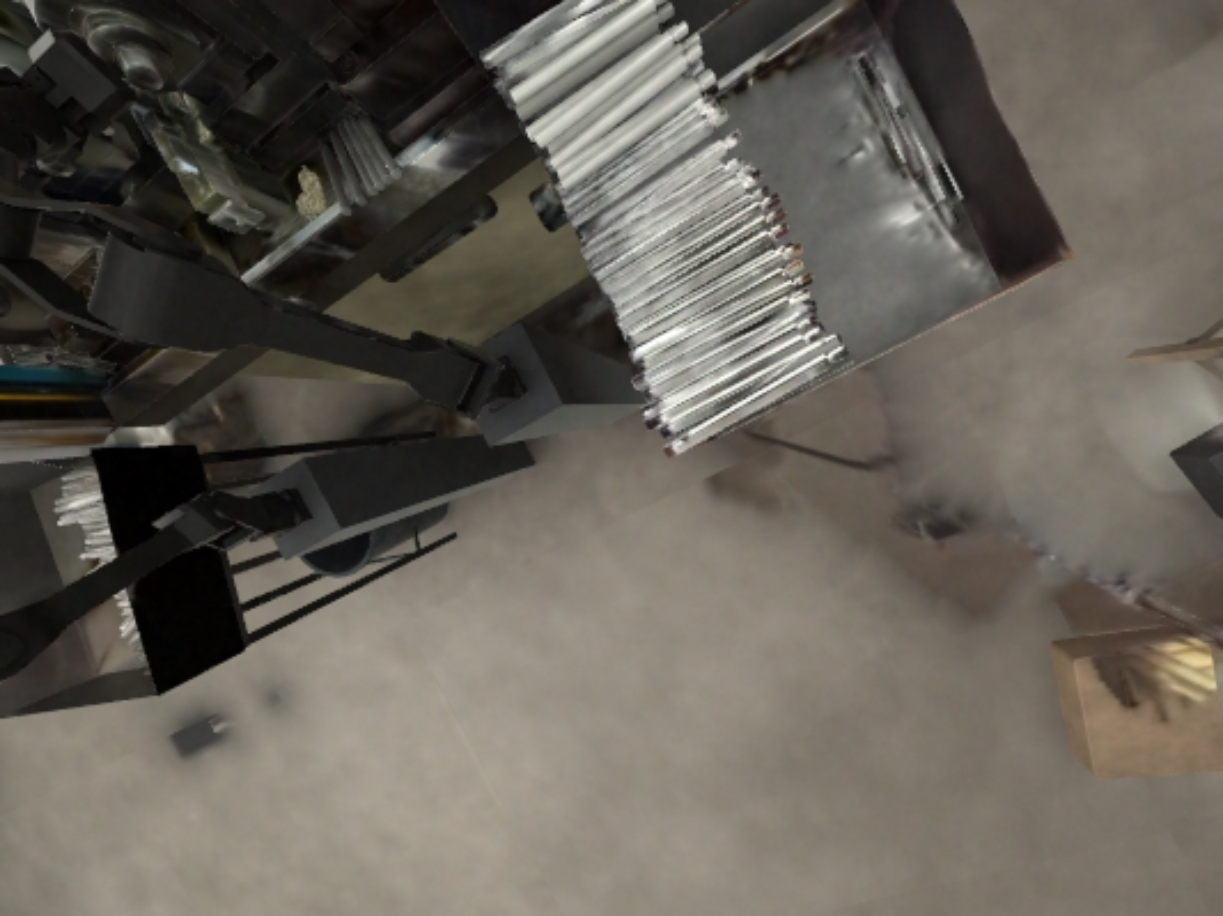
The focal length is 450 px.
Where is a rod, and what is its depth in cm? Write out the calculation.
Pixel: (744, 253)
Opposite edges: (617, 325), (786, 226)
Apparent size = √((786 - 617)² + (325 - 226)²) = 196 px
True size ≈ 17.0 cm
Distance from the camera = focal length × true size / apparent size = 450 × 17.0 / 196 = 39.0 cm
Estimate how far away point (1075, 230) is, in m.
1.229
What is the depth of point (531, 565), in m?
1.653
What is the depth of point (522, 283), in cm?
129.6
